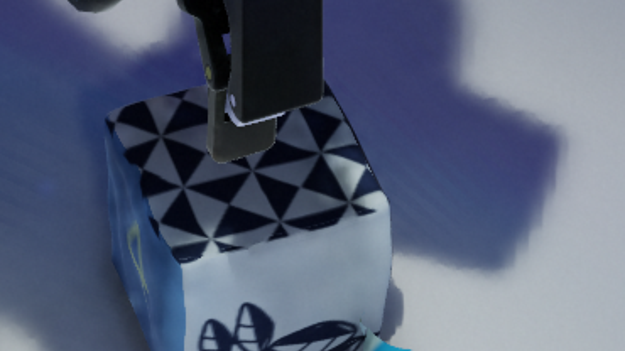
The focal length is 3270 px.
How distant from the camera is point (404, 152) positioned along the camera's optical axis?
126.3 centimetres

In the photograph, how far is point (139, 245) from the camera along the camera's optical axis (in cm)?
115.1

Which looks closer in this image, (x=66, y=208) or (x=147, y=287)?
(x=147, y=287)

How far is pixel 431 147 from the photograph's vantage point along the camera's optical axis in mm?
1265

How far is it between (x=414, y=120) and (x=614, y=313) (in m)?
0.12

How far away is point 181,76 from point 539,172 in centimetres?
14.6

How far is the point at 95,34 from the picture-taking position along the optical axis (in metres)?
1.29

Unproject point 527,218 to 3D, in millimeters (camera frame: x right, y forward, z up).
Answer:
(82, 1244, -16)

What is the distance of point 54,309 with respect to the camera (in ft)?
3.94

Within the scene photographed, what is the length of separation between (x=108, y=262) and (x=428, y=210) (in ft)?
0.41

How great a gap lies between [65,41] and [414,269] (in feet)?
0.58

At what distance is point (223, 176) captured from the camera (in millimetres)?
1141

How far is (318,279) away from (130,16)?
0.20m

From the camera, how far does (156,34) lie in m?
1.30

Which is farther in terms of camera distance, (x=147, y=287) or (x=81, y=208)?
(x=81, y=208)

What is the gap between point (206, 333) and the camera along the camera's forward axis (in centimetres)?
114.5

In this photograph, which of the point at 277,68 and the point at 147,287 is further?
the point at 147,287

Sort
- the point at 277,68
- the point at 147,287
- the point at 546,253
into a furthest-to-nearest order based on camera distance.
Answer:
the point at 546,253, the point at 147,287, the point at 277,68

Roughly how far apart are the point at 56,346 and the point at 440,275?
14.7 centimetres

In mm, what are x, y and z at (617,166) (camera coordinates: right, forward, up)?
(118, 1265, 4)

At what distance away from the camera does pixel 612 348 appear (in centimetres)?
120.4

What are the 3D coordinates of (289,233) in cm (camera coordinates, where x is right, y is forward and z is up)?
(-0.8, 112.5, -2.0)

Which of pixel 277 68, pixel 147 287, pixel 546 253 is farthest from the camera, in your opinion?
pixel 546 253
